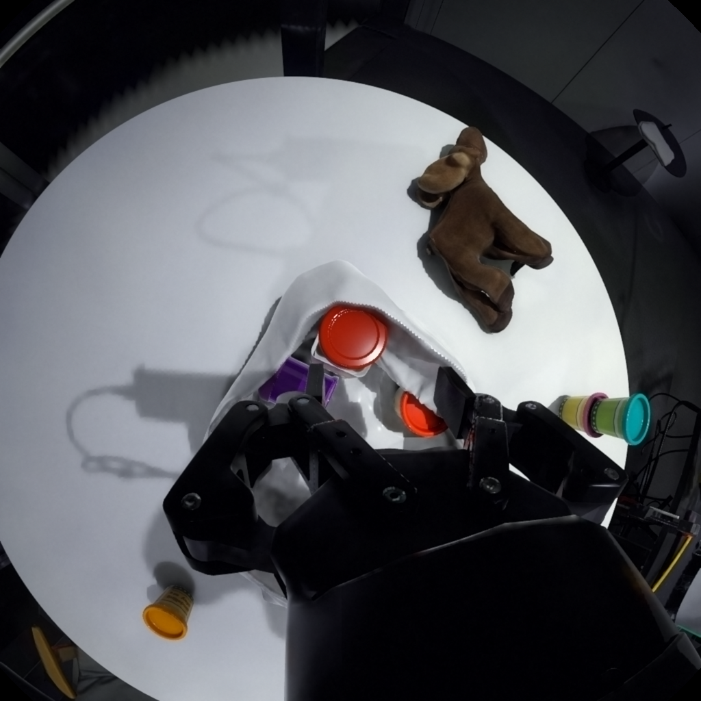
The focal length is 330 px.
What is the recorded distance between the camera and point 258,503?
25.5 centimetres

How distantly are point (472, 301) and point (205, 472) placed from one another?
297 millimetres

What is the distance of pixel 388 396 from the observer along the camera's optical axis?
0.308 meters

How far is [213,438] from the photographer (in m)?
0.092

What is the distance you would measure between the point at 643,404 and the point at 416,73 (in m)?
1.722

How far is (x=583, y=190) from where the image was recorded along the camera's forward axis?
122.9 centimetres

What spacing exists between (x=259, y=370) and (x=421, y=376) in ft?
0.387

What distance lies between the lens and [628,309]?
1199 mm

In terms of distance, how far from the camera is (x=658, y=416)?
118.3cm

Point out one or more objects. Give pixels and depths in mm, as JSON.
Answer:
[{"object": "play dough tub", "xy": [604, 420], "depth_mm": 253}, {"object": "brown toy animal", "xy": [503, 234], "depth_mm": 276}]

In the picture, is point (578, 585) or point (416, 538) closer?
point (578, 585)

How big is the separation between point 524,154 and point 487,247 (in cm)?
140.8

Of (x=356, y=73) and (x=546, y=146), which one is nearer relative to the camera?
(x=356, y=73)

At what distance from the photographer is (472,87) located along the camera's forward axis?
121.5 centimetres

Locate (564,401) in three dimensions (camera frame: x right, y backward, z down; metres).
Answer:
(0.256, -0.329, 0.061)

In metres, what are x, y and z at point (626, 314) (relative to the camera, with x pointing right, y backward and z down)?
(1.354, -1.194, -0.177)

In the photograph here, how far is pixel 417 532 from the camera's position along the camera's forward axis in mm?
66

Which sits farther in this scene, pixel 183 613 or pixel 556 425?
pixel 183 613
